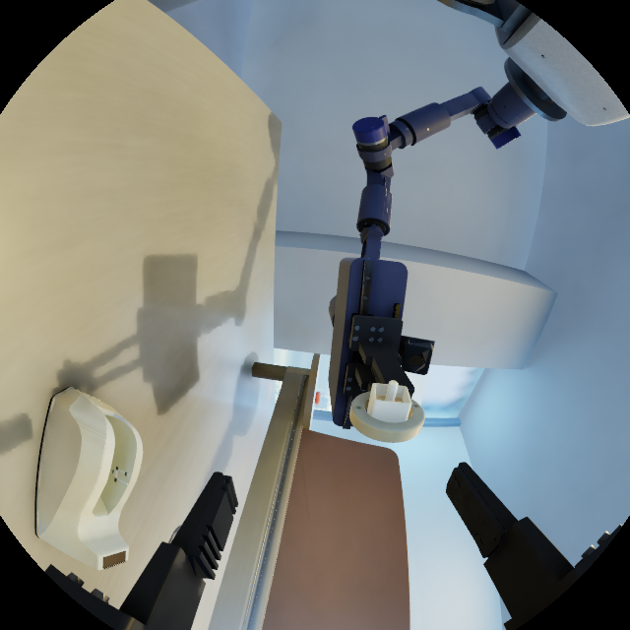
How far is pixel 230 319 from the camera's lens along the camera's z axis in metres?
0.420

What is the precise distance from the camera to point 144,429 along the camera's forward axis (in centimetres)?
19.6

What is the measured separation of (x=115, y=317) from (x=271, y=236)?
0.494m

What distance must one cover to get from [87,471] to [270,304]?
624 millimetres

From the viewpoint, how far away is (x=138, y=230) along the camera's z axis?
17.2cm

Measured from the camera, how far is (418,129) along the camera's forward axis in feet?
1.360

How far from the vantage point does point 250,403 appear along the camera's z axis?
0.586 m

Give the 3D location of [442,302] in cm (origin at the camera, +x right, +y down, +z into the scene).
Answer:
(88.1, -8.5, 162.8)

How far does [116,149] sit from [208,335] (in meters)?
0.265

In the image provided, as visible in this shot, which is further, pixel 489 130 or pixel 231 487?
pixel 489 130

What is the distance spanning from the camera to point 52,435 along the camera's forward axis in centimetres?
8.4

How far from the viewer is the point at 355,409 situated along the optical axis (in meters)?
0.117

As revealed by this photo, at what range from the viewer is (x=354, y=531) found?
270mm

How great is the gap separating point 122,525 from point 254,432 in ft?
1.709

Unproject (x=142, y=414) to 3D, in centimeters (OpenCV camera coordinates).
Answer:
(-16.6, 9.6, 19.5)

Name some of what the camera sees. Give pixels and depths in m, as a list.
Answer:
- white tape hub insert (397,400): 0.121 m
- white tape dispenser (98,475): 0.085 m

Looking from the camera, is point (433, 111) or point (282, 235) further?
point (282, 235)

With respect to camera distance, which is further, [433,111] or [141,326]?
[433,111]
